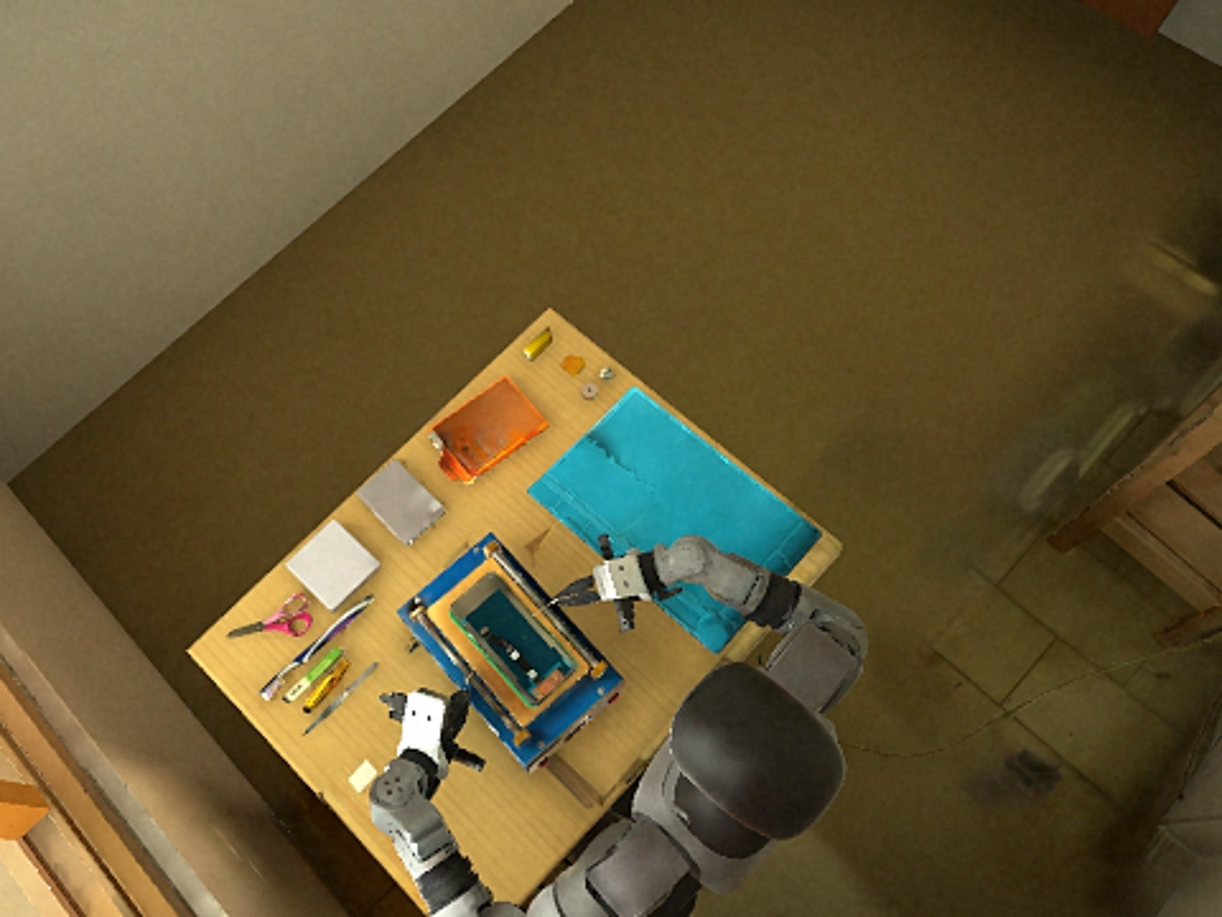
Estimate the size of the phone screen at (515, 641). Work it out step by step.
Physical size ≈ 16.6 cm
Edges: (469, 588), (557, 689)
Size in pixels = √((557 - 469)² + (689 - 588)²) = 134 px
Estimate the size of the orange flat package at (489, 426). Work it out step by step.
Physical size ≈ 16.2 cm
Edges: (438, 463), (529, 399)
Size in pixels = √((529 - 438)² + (463 - 399)²) = 111 px
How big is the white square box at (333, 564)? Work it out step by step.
Physical size ≈ 9.8 cm
Edges: (310, 541), (358, 589)
Size in pixels = √((358 - 310)² + (589 - 541)²) = 68 px
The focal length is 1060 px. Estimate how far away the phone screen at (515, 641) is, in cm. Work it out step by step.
Distance from the camera = focal length · physical size / size in pixels = 1060 · 16.6 / 134 = 131.3 cm
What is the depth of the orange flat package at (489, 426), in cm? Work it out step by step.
Distance from the camera = focal length · physical size / size in pixels = 1060 · 16.2 / 111 = 154.7 cm
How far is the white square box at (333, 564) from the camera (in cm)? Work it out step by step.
Distance from the camera = focal length · physical size / size in pixels = 1060 · 9.8 / 68 = 152.8 cm
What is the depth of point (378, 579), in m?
1.469
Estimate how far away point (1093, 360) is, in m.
2.341
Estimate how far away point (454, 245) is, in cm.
257.0
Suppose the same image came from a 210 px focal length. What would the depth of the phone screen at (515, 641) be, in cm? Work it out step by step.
Distance from the camera = focal length · physical size / size in pixels = 210 · 16.6 / 134 = 26.0 cm
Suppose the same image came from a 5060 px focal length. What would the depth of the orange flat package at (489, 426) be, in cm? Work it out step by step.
Distance from the camera = focal length · physical size / size in pixels = 5060 · 16.2 / 111 = 738.5 cm
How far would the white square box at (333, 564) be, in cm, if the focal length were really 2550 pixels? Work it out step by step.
Distance from the camera = focal length · physical size / size in pixels = 2550 · 9.8 / 68 = 367.5 cm
